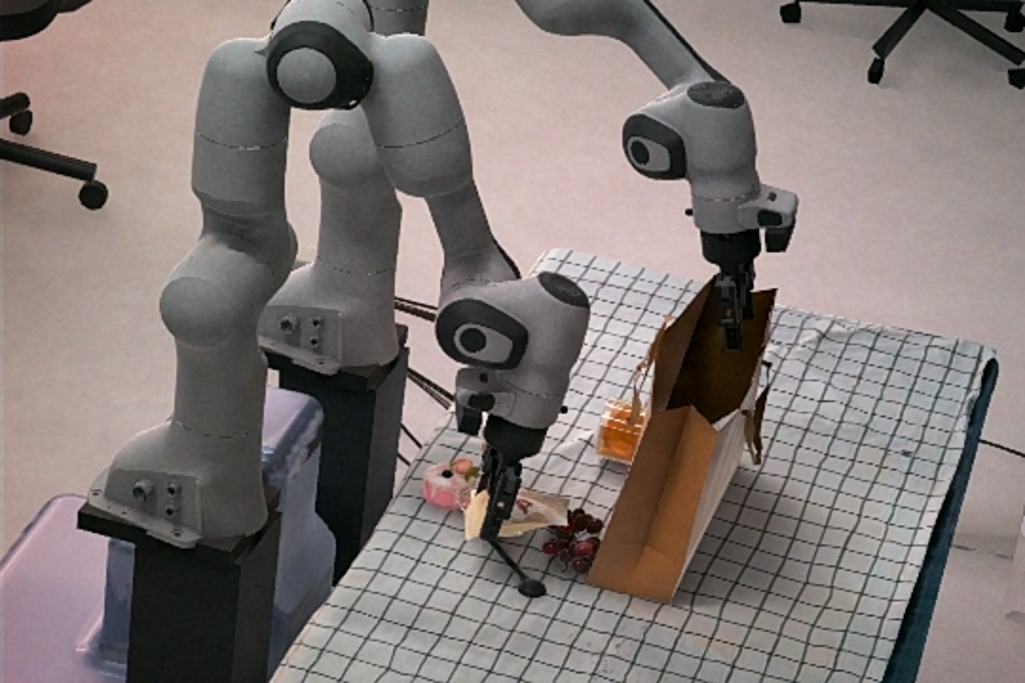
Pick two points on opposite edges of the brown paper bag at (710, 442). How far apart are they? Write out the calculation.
True span ≈ 18.5 cm
Opposite edges: (624, 422), (761, 455)
Span in pixels = sqrt((761 - 624)^2 + (455 - 422)^2) = 141 px
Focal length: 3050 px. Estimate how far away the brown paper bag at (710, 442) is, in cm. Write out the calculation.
Depth = focal length * true span / span in pixels = 3050 * 18.5 / 141 = 400.2 cm
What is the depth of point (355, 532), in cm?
430.0
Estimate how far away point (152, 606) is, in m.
3.821
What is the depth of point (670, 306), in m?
4.524
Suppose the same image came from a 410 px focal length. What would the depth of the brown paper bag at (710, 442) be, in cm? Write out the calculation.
Depth = focal length * true span / span in pixels = 410 * 18.5 / 141 = 53.8 cm
